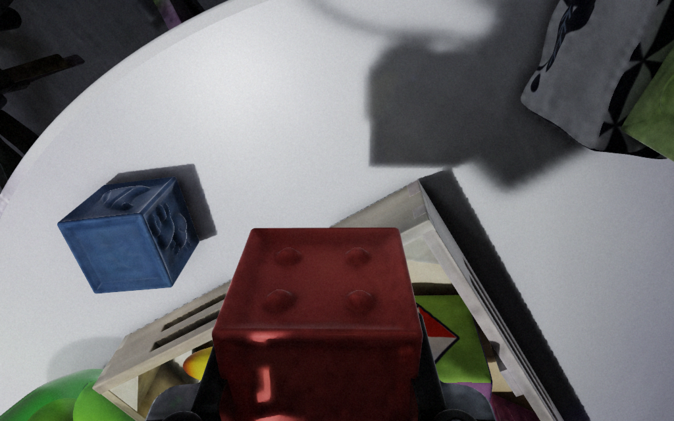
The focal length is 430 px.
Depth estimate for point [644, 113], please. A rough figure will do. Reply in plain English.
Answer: Depth: 17cm.
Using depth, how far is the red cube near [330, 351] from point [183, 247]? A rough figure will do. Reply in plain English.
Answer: ~21cm
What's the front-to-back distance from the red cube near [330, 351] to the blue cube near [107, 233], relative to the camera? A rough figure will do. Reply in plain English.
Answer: Looks like 14cm.
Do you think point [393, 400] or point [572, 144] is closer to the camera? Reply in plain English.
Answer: I'd say point [393, 400].
